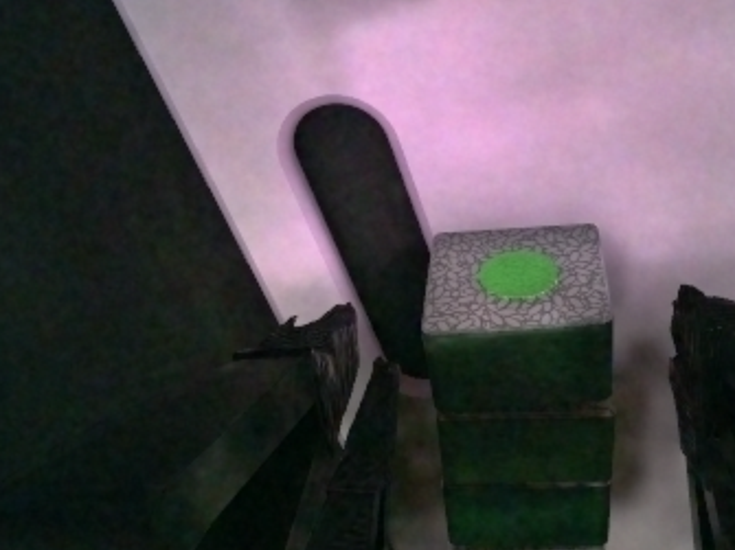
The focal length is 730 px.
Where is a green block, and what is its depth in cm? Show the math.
Location: (536, 518)
Edges: (445, 513), (609, 513)
Size in pixels = 609 - 445 = 164 px
Real size ≈ 3.7 cm
Distance from the camera = focal length · real size / size in pixels = 730 · 3.7 / 164 = 16.5 cm
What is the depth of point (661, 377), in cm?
19.1
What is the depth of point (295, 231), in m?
0.169
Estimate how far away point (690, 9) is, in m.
0.142
